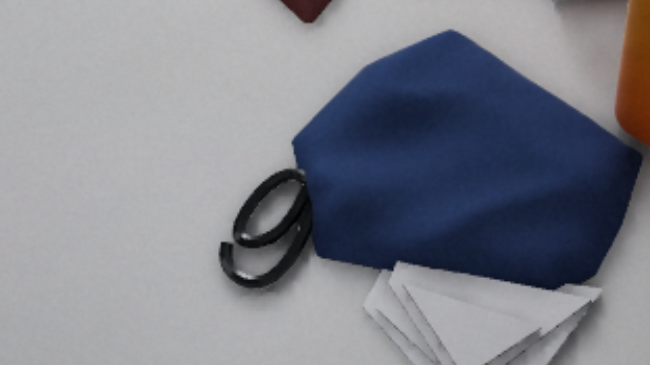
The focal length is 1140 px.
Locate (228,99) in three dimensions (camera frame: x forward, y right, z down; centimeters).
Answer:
(83.0, -7.1, -6.1)

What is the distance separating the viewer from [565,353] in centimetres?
70.0

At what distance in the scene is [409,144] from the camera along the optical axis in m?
0.769

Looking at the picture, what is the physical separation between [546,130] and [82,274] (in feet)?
1.067

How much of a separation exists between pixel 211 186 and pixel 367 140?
0.114 m

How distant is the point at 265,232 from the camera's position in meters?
0.770

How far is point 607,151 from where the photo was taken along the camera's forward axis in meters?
0.741

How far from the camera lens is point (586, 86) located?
795mm

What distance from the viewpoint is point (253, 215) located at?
30.63 inches

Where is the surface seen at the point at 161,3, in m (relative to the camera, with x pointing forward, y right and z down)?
(0.886, -0.129, -0.141)

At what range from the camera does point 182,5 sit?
2.894 feet

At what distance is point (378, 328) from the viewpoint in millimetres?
725

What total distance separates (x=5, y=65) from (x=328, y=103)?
25.9cm

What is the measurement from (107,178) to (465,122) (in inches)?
10.10
